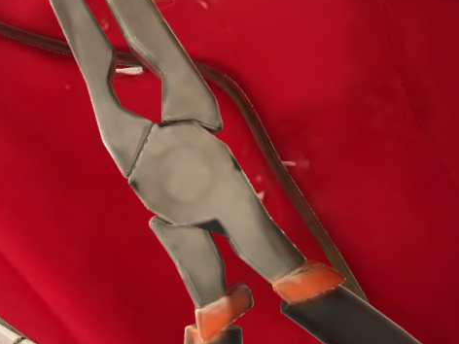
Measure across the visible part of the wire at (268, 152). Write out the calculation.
Actual size ≈ 9.7 cm
Edges: (210, 66), (363, 292)
Apparent size = √((363 - 210)² + (292 - 66)²) = 273 px
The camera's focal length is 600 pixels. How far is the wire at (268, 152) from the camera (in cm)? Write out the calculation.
Distance = focal length · actual size / apparent size = 600 · 9.7 / 273 = 21.3 cm
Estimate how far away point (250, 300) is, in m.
0.100
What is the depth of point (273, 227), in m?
0.100
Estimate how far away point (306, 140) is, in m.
0.214
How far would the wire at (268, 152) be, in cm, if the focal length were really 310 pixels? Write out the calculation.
Distance = focal length · actual size / apparent size = 310 · 9.7 / 273 = 11.0 cm
